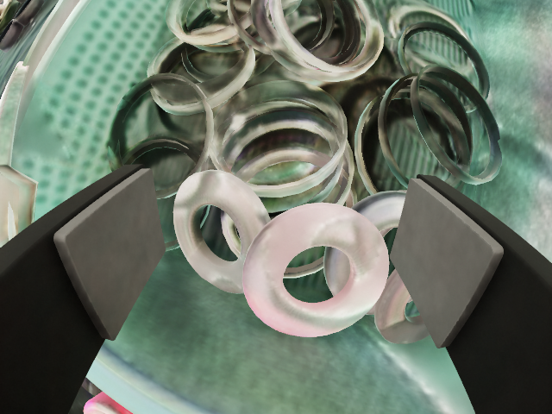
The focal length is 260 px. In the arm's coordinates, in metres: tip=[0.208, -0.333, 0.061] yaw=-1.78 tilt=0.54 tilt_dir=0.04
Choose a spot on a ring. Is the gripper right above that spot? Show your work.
Ring: pixel (246, 126)
Spot straight below the gripper: (287, 219)
Error right in the image: about -0.027 m
Error up in the image: about 0.049 m
Image right, in the arm's axes = (cos(yaw), sin(yaw)) = (cos(-1.78), sin(-1.78)) = (-0.208, -0.978)
Image up, in the arm's axes = (-sin(yaw), cos(yaw)) = (0.978, -0.208)
Move = error right * image right + error up * image up = -0.027 * (-0.208, -0.978) + 0.049 * (0.978, -0.208) = (0.054, 0.016) m
Goal = tip + move = (0.208, -0.333) + (0.054, 0.016) = (0.262, -0.317) m
Length of the move = sqrt(0.054^2 + 0.016^2) = 0.056 m
Lined up (within 0.02 m)? 0.056 >= 0.02, so no
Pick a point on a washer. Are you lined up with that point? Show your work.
Washer: pixel (259, 285)
Spot straight below the gripper: (287, 219)
Error right in the image: about -0.011 m
Error up in the image: about -0.025 m
Image right, in the arm's axes = (cos(yaw), sin(yaw)) = (cos(-1.78), sin(-1.78)) = (-0.208, -0.978)
Image up, in the arm's axes = (-sin(yaw), cos(yaw)) = (0.978, -0.208)
Move = error right * image right + error up * image up = -0.011 * (-0.208, -0.978) + (-0.025) * (0.978, -0.208) = (-0.022, 0.016) m
Goal = tip + move = (0.208, -0.333) + (-0.022, 0.016) = (0.186, -0.317) m
Length of the move = sqrt((-0.022)^2 + 0.016^2) = 0.027 m
Lined up (within 0.02 m)? 0.027 >= 0.02, so no
